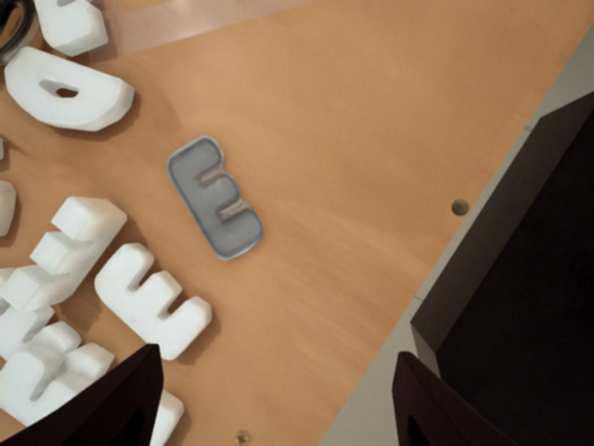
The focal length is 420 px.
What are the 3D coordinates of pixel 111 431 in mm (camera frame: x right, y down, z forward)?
(-35, 40, 80)

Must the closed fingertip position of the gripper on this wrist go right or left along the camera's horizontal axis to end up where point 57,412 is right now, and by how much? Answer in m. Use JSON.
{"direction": "left", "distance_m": 0.037}

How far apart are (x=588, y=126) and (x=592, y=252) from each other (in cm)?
18.7

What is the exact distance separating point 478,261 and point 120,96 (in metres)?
0.630

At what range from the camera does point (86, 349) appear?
23.3 cm

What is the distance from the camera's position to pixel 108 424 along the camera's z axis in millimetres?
78

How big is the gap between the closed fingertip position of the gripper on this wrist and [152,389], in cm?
3.1

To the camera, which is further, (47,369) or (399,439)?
(47,369)

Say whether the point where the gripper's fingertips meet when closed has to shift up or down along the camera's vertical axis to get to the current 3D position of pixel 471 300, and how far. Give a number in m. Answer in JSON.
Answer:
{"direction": "down", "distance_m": 0.081}

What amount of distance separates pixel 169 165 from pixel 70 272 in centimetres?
7.8

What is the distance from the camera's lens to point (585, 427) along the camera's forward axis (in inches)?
24.57

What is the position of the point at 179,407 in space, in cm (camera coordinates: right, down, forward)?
(-6.6, 10.3, 23.4)

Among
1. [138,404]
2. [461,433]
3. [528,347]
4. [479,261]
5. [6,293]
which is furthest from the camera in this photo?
[479,261]

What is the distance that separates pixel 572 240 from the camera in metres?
0.624

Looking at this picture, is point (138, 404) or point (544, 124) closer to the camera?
point (138, 404)

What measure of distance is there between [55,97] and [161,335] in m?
0.143

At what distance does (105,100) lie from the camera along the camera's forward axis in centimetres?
22.7

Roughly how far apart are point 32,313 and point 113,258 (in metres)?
0.056

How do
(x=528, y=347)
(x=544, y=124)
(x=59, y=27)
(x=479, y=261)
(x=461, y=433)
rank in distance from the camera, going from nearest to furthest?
1. (x=461, y=433)
2. (x=59, y=27)
3. (x=528, y=347)
4. (x=479, y=261)
5. (x=544, y=124)

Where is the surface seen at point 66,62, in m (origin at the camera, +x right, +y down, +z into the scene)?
(-0.126, -0.088, 0.229)

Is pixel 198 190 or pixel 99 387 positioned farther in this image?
pixel 198 190

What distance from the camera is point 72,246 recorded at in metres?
0.211

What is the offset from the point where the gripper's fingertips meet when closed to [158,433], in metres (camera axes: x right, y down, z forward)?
(-0.070, 0.076, 0.117)

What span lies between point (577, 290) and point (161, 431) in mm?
634

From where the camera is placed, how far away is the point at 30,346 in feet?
0.759

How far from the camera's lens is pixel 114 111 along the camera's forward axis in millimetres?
231

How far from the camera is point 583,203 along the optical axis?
62.3cm
